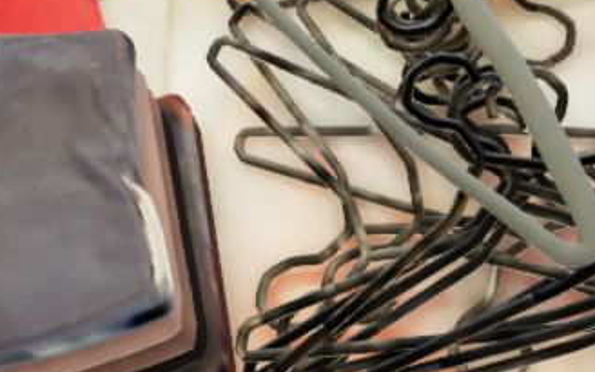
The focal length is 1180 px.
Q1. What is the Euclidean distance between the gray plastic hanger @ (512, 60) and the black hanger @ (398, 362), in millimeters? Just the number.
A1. 180

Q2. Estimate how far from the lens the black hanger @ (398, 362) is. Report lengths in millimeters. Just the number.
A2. 604

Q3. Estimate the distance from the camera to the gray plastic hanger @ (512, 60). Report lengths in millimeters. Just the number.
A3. 651

